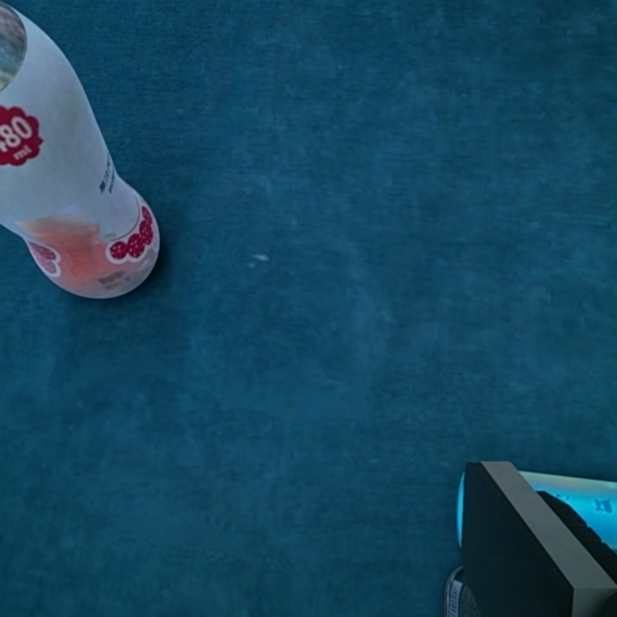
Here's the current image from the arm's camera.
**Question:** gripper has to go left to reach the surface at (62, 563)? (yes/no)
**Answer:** yes

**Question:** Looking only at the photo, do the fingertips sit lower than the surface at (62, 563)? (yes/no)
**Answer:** No.

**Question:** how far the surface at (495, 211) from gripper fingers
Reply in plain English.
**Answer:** The surface at (495, 211) is located 303 millimeters from the end effector's fingertips.

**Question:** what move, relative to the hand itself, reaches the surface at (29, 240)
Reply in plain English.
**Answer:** The TCP reaches the surface at (29, 240) after a tool-frame translation of 115 millimeters left, 45 millimeters up and 162 millimeters forward.

